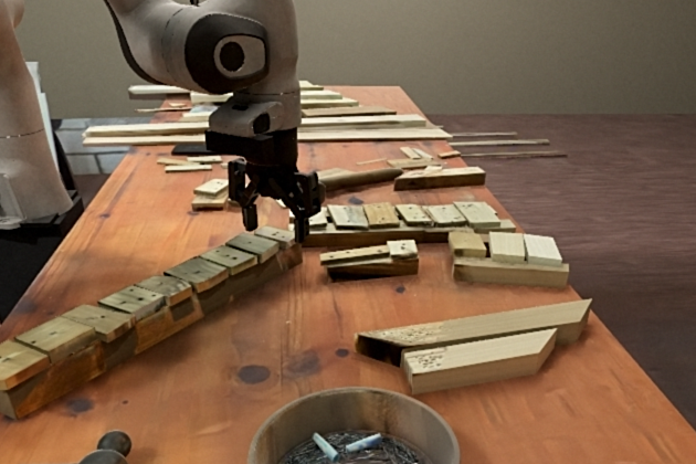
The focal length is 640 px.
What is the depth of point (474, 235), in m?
0.993
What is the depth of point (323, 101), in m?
1.826
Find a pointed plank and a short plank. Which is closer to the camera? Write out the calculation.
Pointed plank: at (566, 319), depth ≈ 78.8 cm
Short plank: at (445, 364), depth ≈ 69.9 cm
Compare the depths: 69.9 < 78.8
Closer to the camera: short plank
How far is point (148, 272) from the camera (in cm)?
93.8
